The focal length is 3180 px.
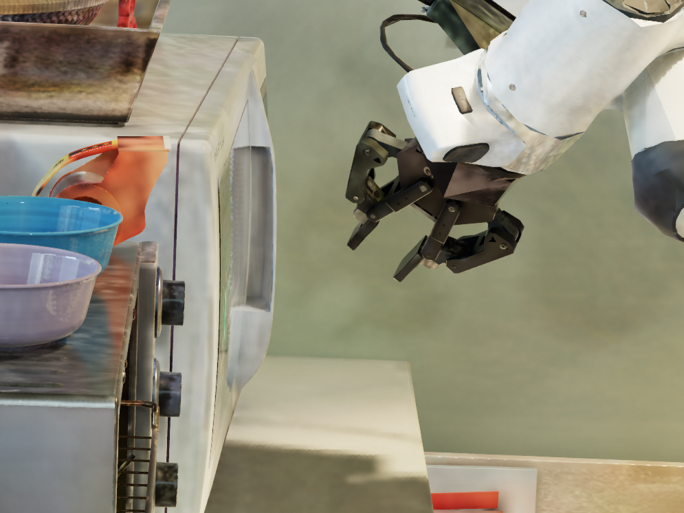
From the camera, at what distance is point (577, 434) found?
111.51 inches

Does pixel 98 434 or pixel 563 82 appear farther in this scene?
pixel 563 82

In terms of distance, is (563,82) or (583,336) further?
(583,336)

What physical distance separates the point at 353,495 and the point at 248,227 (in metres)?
0.251

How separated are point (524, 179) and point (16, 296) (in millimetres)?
1123

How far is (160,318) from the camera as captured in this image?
6.639 feet

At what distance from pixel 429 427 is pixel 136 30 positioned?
2.579ft

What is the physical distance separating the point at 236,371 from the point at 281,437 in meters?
0.064

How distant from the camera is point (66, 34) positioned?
2.139 meters

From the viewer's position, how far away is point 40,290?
1.718m

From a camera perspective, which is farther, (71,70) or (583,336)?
(583,336)

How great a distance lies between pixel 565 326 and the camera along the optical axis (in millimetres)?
2811

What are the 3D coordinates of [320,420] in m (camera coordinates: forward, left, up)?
(2.606, 0.017, -0.134)

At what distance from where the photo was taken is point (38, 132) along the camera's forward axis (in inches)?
84.28

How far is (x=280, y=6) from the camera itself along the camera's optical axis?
9.014ft

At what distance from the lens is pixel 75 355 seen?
1742 millimetres

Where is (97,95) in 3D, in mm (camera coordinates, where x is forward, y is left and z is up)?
(2161, 166, 109)
